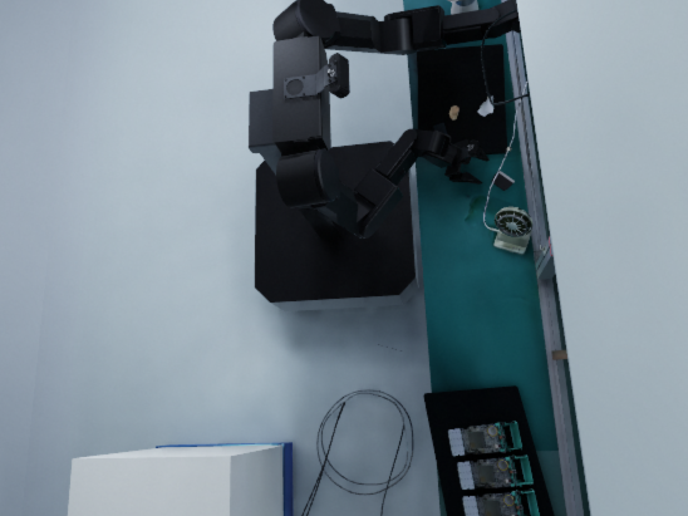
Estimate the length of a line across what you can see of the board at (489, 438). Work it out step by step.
Real span ≈ 17.7 cm
Edges: (449, 445), (519, 434)
Apparent span = √((519 - 449)² + (445 - 434)²) = 71 px
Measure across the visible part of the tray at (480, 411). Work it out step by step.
Real span ≈ 24.9 cm
Edges: (438, 472), (536, 453)
Apparent span = √((536 - 438)² + (472 - 453)²) = 100 px
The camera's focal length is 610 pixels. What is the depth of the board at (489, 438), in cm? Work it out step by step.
Depth = focal length × real span / apparent span = 610 × 17.7 / 71 = 152.1 cm
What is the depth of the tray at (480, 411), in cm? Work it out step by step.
Depth = focal length × real span / apparent span = 610 × 24.9 / 100 = 151.9 cm
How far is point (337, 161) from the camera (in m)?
2.388
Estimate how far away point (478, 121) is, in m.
1.808
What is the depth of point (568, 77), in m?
1.248
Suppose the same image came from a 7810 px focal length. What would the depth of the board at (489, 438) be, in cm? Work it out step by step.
Depth = focal length × real span / apparent span = 7810 × 17.7 / 71 = 1947.0 cm
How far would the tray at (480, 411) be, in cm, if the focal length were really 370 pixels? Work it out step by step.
Depth = focal length × real span / apparent span = 370 × 24.9 / 100 = 92.1 cm
